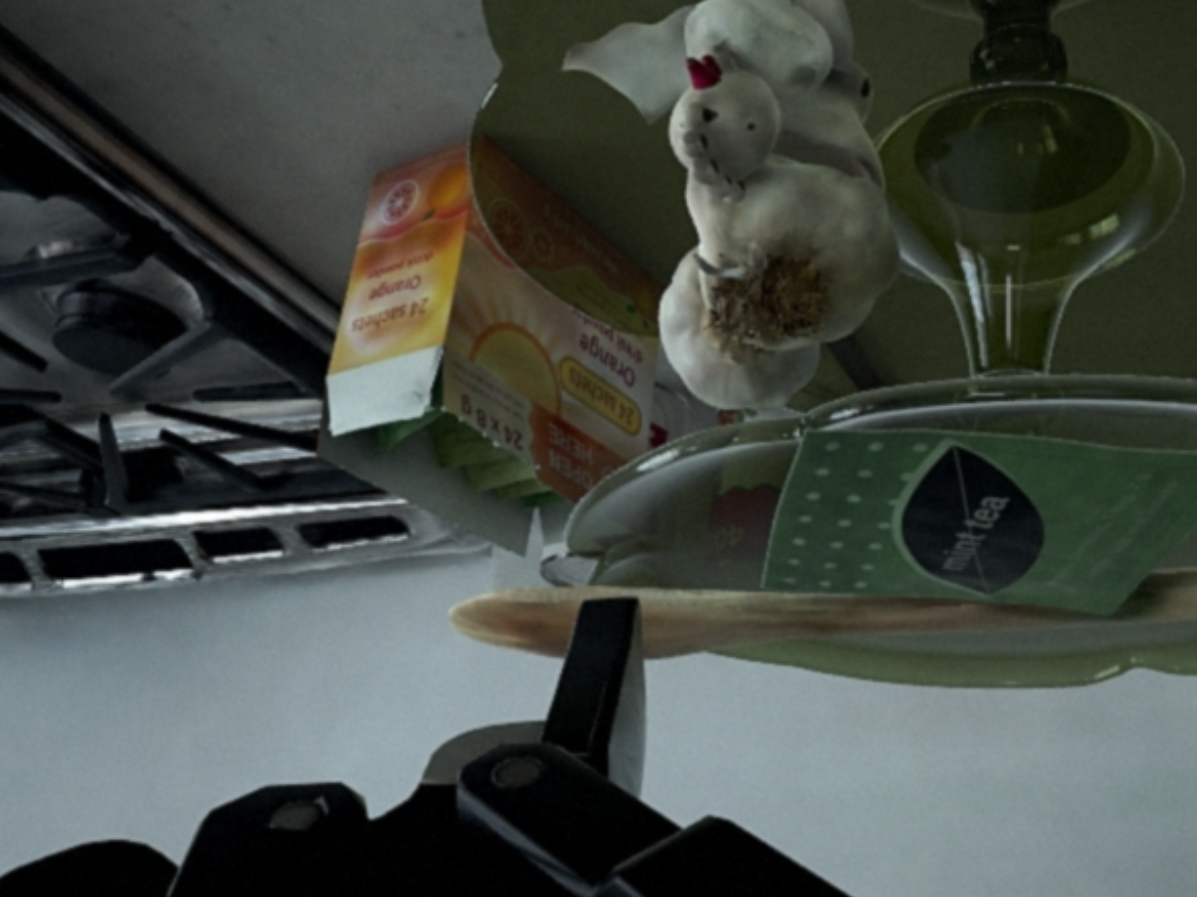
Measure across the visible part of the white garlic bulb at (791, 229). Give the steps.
Physical span ≈ 4.6 cm
Edge pixels: (779, 155), (810, 343)
Span in the image = √((810 − 779)² + (343 − 155)²) = 191 px
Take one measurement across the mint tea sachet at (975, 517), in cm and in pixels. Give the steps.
Physical span ≈ 8.4 cm
Edge pixels: (779, 503), (1188, 534)
Span in the image = √((1188 − 779)² + (534 − 503)²) = 410 px
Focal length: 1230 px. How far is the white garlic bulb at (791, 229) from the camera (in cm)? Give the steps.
Distance = focal length × physical span ÷ span in the image = 1230 × 4.6 ÷ 191 = 29.6 cm
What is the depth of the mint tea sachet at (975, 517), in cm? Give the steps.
Distance = focal length × physical span ÷ span in the image = 1230 × 8.4 ÷ 410 = 25.2 cm
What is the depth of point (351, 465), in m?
0.519
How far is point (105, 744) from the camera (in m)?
0.901
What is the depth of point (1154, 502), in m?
0.240
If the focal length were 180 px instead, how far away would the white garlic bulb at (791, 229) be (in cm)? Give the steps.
Distance = focal length × physical span ÷ span in the image = 180 × 4.6 ÷ 191 = 4.3 cm
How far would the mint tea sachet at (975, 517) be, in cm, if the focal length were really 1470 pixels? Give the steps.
Distance = focal length × physical span ÷ span in the image = 1470 × 8.4 ÷ 410 = 30.1 cm
